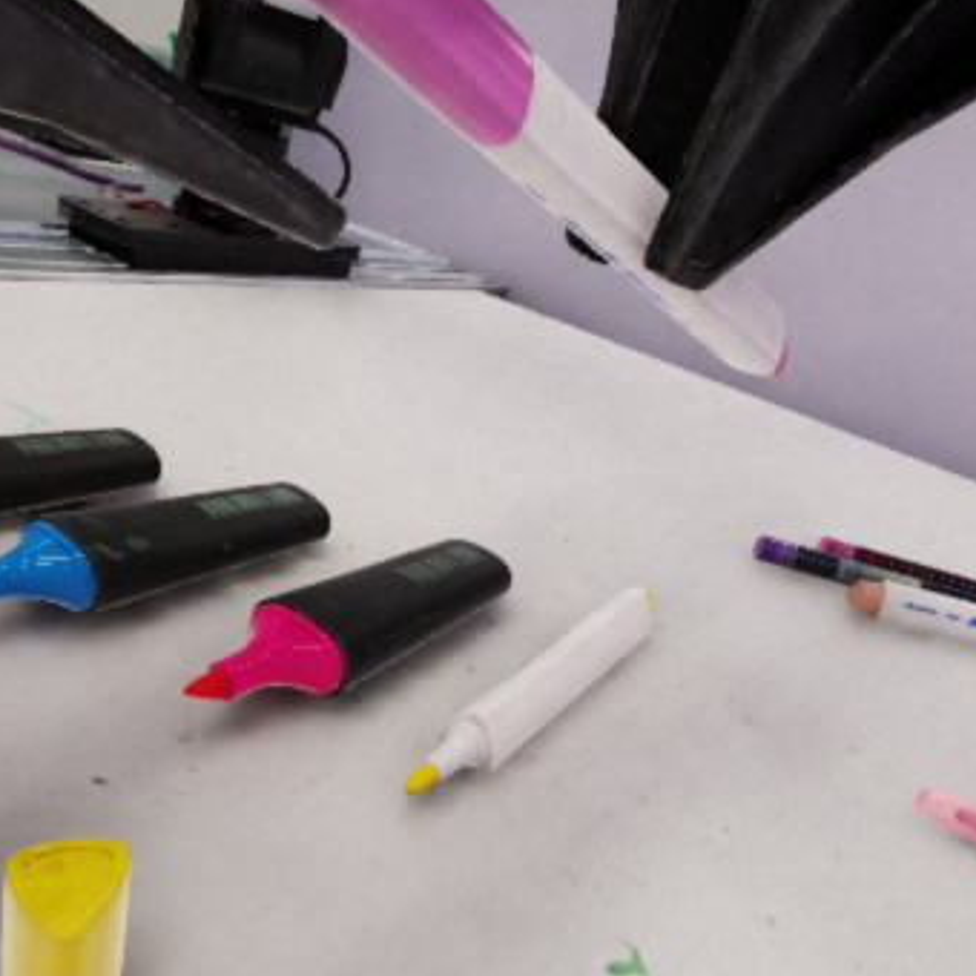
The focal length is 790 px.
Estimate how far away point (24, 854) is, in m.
0.086
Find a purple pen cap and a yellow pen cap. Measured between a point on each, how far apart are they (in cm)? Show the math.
Purple pen cap: at (429, 55), depth ≈ 9.0 cm
Yellow pen cap: at (44, 934), depth ≈ 8.0 cm
Offset in the image plane ≈ 10.3 cm
Depth offset = 9.0 - 8.0 = 1.0 cm
Distance = √(offset in the image plane² + depth offset²) = √(10.3² + 1.0²) = 10.3 cm
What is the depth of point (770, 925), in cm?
14.4
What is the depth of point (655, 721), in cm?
19.1
